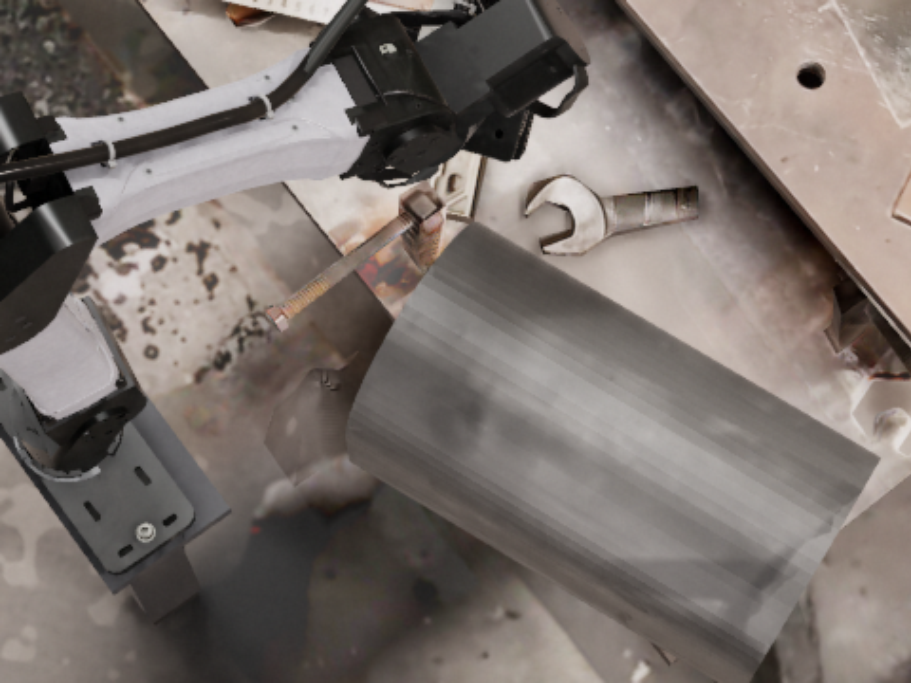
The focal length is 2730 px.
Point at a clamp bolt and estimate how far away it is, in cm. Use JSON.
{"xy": [283, 315], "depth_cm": 179.1}
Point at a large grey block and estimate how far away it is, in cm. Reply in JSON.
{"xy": [532, 405], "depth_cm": 171.0}
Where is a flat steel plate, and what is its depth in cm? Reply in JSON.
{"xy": [875, 61], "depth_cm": 176.6}
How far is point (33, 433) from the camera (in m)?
1.752
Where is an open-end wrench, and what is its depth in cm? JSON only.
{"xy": [634, 211], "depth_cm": 189.9}
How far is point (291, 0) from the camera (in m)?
1.916
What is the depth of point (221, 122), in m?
1.451
